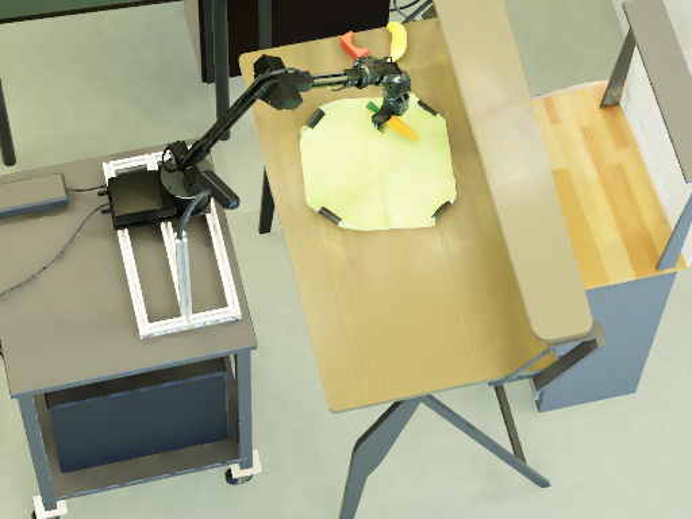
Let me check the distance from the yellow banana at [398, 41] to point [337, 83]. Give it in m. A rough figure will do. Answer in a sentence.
Going straight from the yellow banana at [398, 41] to point [337, 83] covers 0.3 meters.
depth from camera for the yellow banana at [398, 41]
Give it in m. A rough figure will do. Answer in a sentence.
In camera coordinates, the yellow banana at [398, 41] has a depth of 4.5 meters.
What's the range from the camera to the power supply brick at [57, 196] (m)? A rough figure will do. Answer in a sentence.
The camera is separated from the power supply brick at [57, 196] by 4.3 meters.
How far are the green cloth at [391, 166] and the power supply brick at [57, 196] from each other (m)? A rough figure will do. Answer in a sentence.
The actual distance between the green cloth at [391, 166] and the power supply brick at [57, 196] is close to 0.7 meters.
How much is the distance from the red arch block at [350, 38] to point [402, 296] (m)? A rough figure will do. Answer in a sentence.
A string stretched from the red arch block at [350, 38] to point [402, 296] would measure 0.6 meters.
